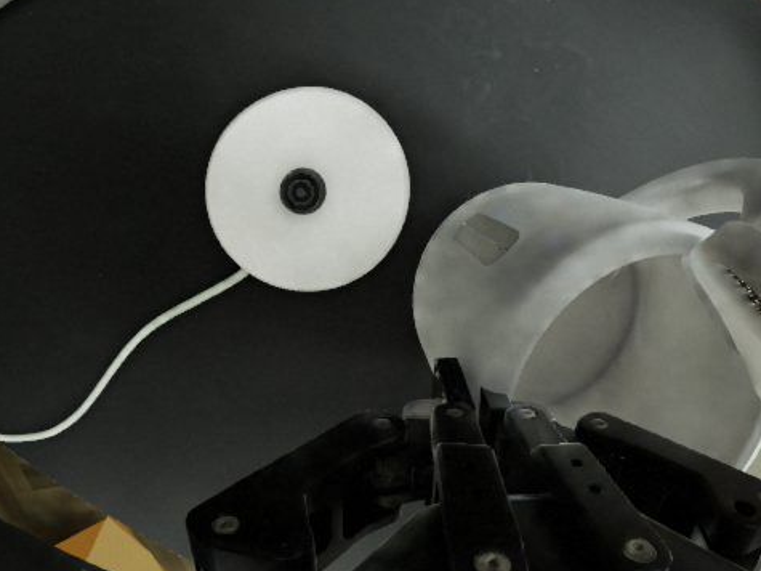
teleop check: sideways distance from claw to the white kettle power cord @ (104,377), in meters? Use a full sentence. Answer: The lateral move that lines the hand up with the white kettle power cord @ (104,377) is 0.24 meters to the left.
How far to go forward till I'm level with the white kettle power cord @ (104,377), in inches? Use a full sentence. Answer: The approach-axis offset between the TCP and the white kettle power cord @ (104,377) is 7 inches.
